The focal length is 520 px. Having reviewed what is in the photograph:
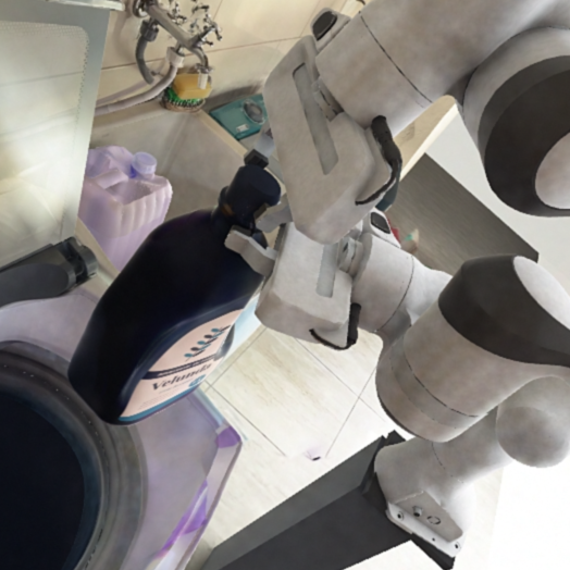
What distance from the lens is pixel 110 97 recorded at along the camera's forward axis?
1.08 metres

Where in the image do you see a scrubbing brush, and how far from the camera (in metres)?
[190,107], 1.239 metres

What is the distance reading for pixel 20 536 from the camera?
1.11 metres

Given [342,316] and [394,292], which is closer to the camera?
[342,316]

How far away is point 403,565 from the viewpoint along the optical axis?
187.9cm

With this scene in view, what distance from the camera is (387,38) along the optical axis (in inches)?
14.22

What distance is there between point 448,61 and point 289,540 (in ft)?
3.43

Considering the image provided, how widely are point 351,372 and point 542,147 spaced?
2.12 meters

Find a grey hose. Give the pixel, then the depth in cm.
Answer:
[143,41], 96.3 cm

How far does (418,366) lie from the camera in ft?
1.38

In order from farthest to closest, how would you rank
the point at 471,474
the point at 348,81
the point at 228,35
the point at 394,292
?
the point at 228,35 > the point at 471,474 > the point at 394,292 > the point at 348,81

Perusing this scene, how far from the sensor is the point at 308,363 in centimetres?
226.7

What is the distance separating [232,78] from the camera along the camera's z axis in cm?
151.1

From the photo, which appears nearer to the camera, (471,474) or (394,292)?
(394,292)

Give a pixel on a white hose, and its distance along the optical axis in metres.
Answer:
[160,85], 0.986 metres

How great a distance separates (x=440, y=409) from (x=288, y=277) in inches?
6.41

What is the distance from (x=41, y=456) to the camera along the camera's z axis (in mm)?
1080

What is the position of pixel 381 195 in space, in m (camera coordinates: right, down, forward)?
(0.067, -0.063, 0.368)

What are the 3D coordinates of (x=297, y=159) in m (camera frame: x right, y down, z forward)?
(0.010, -0.100, 0.421)

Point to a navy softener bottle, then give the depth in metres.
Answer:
(126, 378), 0.555 metres

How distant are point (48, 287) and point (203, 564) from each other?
112.1cm
